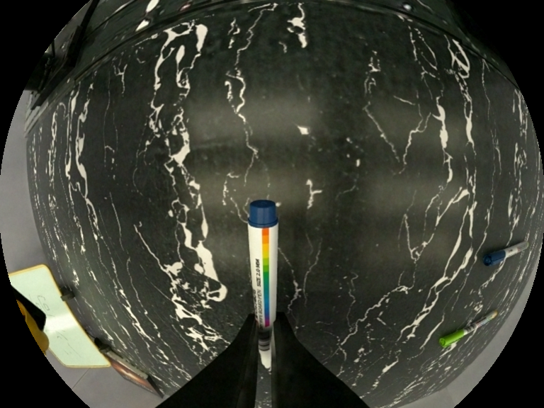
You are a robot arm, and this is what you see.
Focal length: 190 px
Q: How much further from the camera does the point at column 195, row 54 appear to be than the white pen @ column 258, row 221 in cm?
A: 2.6 cm
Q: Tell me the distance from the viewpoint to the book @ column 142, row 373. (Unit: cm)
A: 22.5 cm
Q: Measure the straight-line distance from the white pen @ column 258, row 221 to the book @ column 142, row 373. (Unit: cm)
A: 50.1 cm
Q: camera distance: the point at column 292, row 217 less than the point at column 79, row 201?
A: Yes
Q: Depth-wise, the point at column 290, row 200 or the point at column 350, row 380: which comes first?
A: The point at column 290, row 200
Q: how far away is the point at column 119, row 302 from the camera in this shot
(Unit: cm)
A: 15.8 cm
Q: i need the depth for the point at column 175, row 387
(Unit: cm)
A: 22.5 cm
